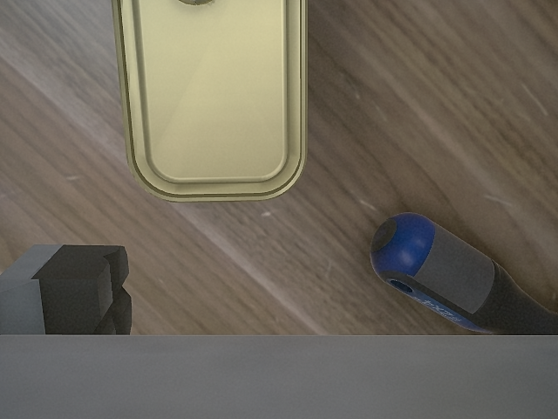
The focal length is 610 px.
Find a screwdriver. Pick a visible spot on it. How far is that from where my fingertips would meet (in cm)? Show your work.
Where the fingertips would meet: pixel (352, 282), depth ~ 10.7 cm
Screwdriver: pixel (417, 257), depth ~ 25.3 cm
Forward = object depth - fingertip depth = 25.3 - 10.7 = 14.6 cm
Right of the fingertips ~ 4.4 cm
Down from the fingertips ~ 0.7 cm
Total distance = sqrt(forward**2 + right**2 + down**2) = sqrt(14.6**2 + 4.4**2 + 0.7**2) = 15.3 cm
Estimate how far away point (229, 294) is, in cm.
29.6
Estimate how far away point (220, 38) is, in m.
0.18
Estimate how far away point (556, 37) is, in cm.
25.9
